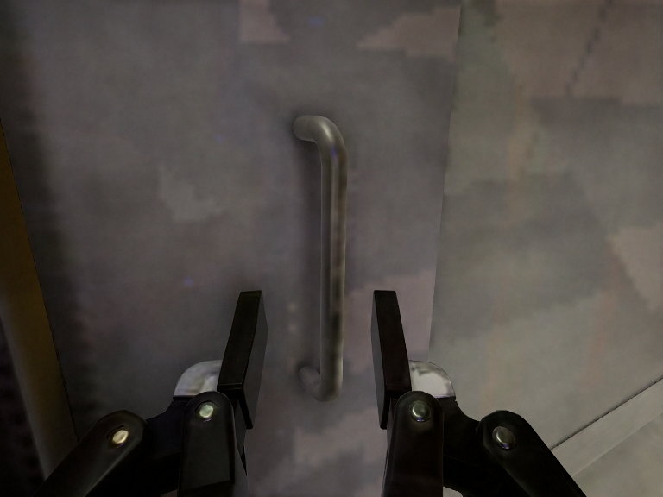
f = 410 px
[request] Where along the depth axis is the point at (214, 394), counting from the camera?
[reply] Close to 4.0 inches.
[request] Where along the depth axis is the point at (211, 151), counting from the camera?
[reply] Close to 5.4 inches.
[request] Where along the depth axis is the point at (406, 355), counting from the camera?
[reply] Close to 4.5 inches.
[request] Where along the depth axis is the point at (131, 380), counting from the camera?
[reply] Close to 5.7 inches.
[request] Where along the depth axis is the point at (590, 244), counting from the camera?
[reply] Close to 11.3 inches.
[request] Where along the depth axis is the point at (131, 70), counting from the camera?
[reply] Close to 4.7 inches.
